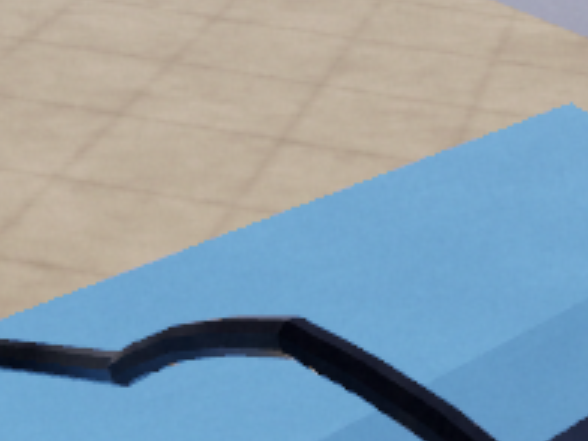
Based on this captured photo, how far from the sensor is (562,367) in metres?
0.440

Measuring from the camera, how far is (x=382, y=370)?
8.37 inches

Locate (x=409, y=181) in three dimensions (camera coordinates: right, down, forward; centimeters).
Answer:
(3.5, -1.2, 50.2)

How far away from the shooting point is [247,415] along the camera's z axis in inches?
14.85

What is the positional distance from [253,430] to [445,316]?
0.244 feet

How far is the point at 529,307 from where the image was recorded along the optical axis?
1.415ft

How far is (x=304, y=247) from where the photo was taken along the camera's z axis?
457 mm

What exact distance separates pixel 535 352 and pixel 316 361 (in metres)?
0.213

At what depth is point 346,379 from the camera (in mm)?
217

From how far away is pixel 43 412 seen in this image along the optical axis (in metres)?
0.375

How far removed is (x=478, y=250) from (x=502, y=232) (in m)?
0.015

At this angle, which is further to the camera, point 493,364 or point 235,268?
point 235,268

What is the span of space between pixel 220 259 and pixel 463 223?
0.242 ft

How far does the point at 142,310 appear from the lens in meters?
0.420

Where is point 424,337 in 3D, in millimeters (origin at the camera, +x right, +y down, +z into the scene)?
(32, 29, 414)
